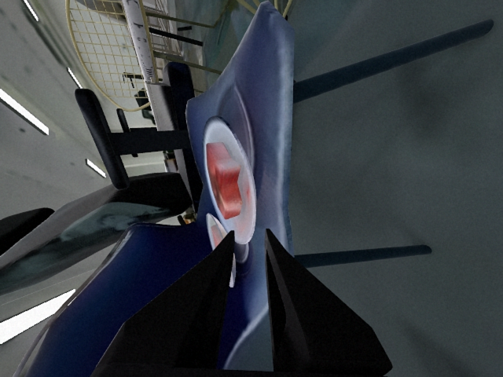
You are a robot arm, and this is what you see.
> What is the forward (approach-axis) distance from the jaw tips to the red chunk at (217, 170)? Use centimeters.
about 6.3 centimeters
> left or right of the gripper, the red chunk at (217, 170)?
left
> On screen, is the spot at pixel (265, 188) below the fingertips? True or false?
false
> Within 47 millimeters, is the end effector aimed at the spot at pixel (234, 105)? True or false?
false
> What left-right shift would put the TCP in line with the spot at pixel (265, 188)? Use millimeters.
right: 16 millimeters
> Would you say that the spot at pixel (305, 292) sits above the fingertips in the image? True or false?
false
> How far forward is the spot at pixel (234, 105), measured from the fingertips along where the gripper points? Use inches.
about 4.7 inches
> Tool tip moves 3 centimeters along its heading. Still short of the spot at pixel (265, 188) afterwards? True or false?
true
